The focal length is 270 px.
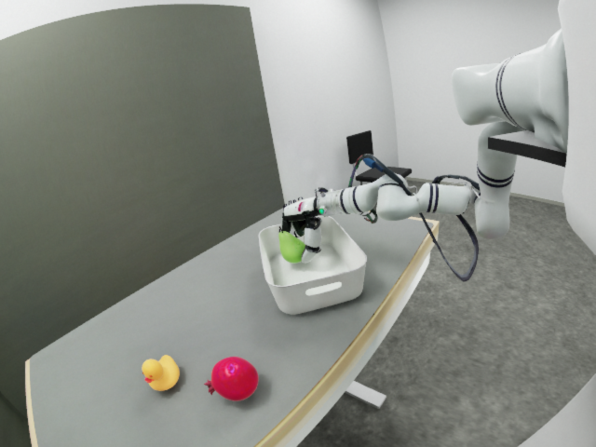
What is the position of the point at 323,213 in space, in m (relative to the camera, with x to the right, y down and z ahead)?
(0.058, -0.022, 0.595)

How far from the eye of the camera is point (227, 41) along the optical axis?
1.381 m

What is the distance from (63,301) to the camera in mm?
979

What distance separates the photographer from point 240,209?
1747 millimetres

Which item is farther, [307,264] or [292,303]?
[307,264]

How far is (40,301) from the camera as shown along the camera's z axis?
874mm

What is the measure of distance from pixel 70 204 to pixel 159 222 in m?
0.525

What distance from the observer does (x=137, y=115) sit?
1.134 m

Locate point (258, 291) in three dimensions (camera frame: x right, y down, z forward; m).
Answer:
(-0.098, 0.169, 0.635)

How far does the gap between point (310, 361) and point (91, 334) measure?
23.28 inches

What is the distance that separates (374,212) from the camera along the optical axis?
0.590 meters

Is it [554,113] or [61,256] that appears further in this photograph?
[61,256]

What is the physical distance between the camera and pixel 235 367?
35.4 cm

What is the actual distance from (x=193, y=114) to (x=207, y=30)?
22.25 inches

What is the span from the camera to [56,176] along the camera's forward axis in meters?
0.889

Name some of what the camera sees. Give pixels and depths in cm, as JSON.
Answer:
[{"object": "yellow duck", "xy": [159, 377], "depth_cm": 36.8}, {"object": "green pear", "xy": [295, 250], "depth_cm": 66.4}, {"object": "pink round fruit", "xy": [234, 372], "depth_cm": 34.7}]

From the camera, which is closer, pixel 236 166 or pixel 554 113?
pixel 554 113

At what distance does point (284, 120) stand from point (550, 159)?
80.37 inches
